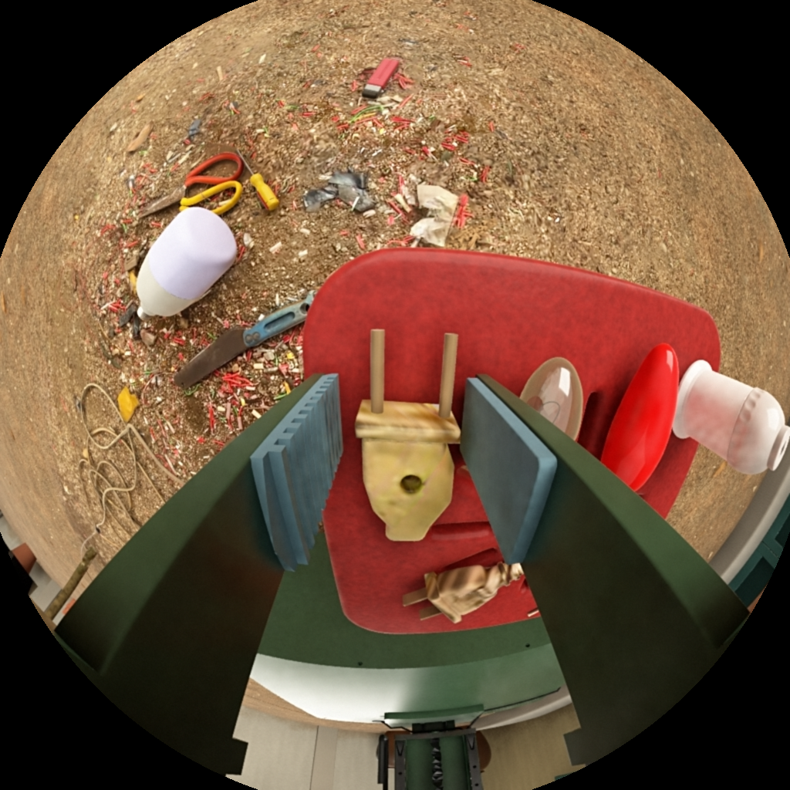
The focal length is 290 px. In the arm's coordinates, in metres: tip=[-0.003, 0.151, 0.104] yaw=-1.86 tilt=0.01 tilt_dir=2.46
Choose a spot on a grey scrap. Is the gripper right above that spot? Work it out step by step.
Grey scrap: pixel (345, 180)
Spot straight below the gripper: (400, 408)
Error right in the image ~ -0.061 m
Error up in the image ~ 0.184 m
Image right, in the arm's axes = (cos(yaw), sin(yaw)) = (cos(-1.86), sin(-1.86)) = (-0.285, -0.958)
Image up, in the arm's axes = (-sin(yaw), cos(yaw)) = (0.958, -0.285)
Move = error right * image right + error up * image up = -0.061 * (-0.285, -0.958) + 0.184 * (0.958, -0.285) = (0.194, 0.006) m
Goal = tip + move = (-0.003, 0.151) + (0.194, 0.006) = (0.191, 0.157) m
Length of the move = sqrt(0.194**2 + 0.006**2) = 0.194 m
Lined up (within 0.02 m)? 0.194 >= 0.02, so no
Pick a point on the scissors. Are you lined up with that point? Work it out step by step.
Scissors: pixel (224, 184)
Spot straight below the gripper: (400, 408)
Error right in the image ~ -0.223 m
Error up in the image ~ 0.206 m
Image right, in the arm's axes = (cos(yaw), sin(yaw)) = (cos(-1.86), sin(-1.86)) = (-0.285, -0.958)
Image up, in the arm's axes = (-sin(yaw), cos(yaw)) = (0.958, -0.285)
Move = error right * image right + error up * image up = -0.223 * (-0.285, -0.958) + 0.206 * (0.958, -0.285) = (0.261, 0.155) m
Goal = tip + move = (-0.003, 0.151) + (0.261, 0.155) = (0.258, 0.306) m
Length of the move = sqrt(0.261**2 + 0.155**2) = 0.304 m
Lined up (within 0.02 m)? 0.304 >= 0.02, so no
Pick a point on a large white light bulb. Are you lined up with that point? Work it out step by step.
Large white light bulb: pixel (171, 284)
Spot straight below the gripper: (400, 408)
Error right in the image ~ -0.241 m
Error up in the image ~ 0.070 m
Image right, in the arm's axes = (cos(yaw), sin(yaw)) = (cos(-1.86), sin(-1.86)) = (-0.285, -0.958)
Image up, in the arm's axes = (-sin(yaw), cos(yaw)) = (0.958, -0.285)
Move = error right * image right + error up * image up = -0.241 * (-0.285, -0.958) + 0.070 * (0.958, -0.285) = (0.136, 0.211) m
Goal = tip + move = (-0.003, 0.151) + (0.136, 0.211) = (0.133, 0.362) m
Length of the move = sqrt(0.136**2 + 0.211**2) = 0.251 m
Lined up (within 0.02 m)? 0.251 >= 0.02, so no
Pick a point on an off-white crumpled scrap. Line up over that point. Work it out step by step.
Off-white crumpled scrap: pixel (437, 213)
Spot straight below the gripper: (400, 408)
Error right in the image ~ 0.047 m
Error up in the image ~ 0.140 m
Image right, in the arm's axes = (cos(yaw), sin(yaw)) = (cos(-1.86), sin(-1.86)) = (-0.285, -0.958)
Image up, in the arm's axes = (-sin(yaw), cos(yaw)) = (0.958, -0.285)
Move = error right * image right + error up * image up = 0.047 * (-0.285, -0.958) + 0.140 * (0.958, -0.285) = (0.121, -0.085) m
Goal = tip + move = (-0.003, 0.151) + (0.121, -0.085) = (0.118, 0.066) m
Length of the move = sqrt(0.121**2 + (-0.085)**2) = 0.148 m
Lined up to begin with (within 0.02 m)? 0.148 >= 0.02, so no
